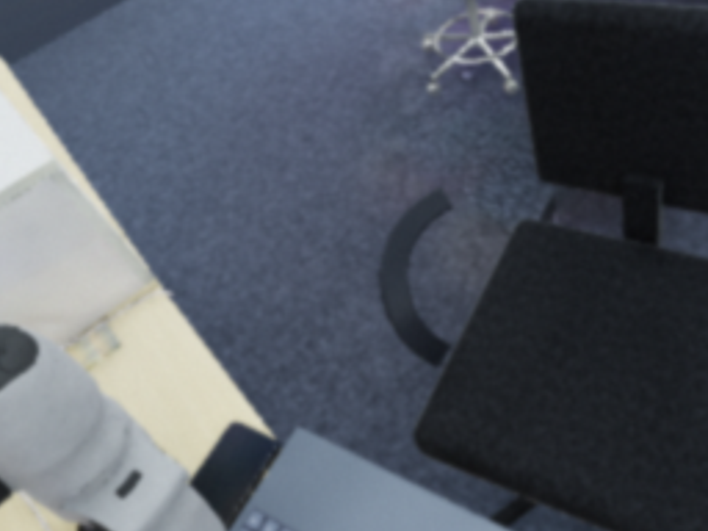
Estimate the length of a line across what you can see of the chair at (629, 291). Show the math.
Real size ≈ 69.3 cm
Edge pixels: (576, 519), (696, 6)
Size in the image = √((696 − 576)² + (519 − 6)²) = 527 px
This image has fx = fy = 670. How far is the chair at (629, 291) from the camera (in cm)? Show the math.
Depth = focal length × real size ÷ size in the image = 670 × 69.3 ÷ 527 = 88.1 cm
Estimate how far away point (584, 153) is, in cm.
111.0
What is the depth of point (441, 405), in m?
1.019
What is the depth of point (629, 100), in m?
0.991
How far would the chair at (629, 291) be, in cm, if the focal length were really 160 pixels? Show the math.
Depth = focal length × real size ÷ size in the image = 160 × 69.3 ÷ 527 = 21.0 cm
